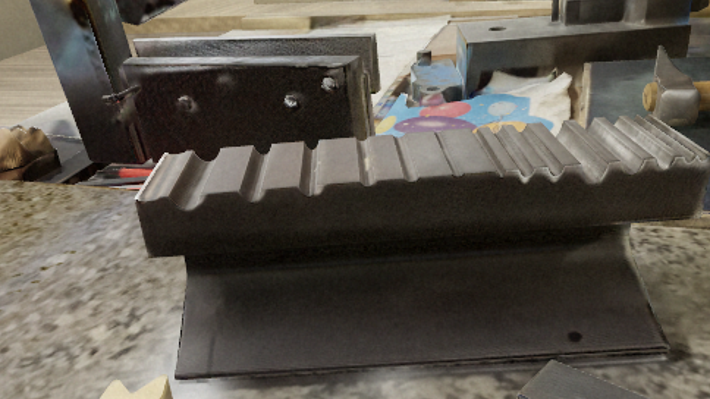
Which has the larger depth value, the surface at [593, 382] or the surface at [90, 81]?
surface at [90, 81]
how much deeper in the frame is the surface at [324, 109] than the dark grooved forming block near [512, 219]
Give it in millimetres. Leave out the unit.
202
What is the depth value of the surface at [613, 222]? Give it in millimetres. Leave out the unit.
305
Find the depth of the surface at [173, 220]. Give it in millimetres. Leave out the unit.
297
Estimate how far from the lens the surface at [285, 140] is. Give it in millimetres. Leave out the unit.
530
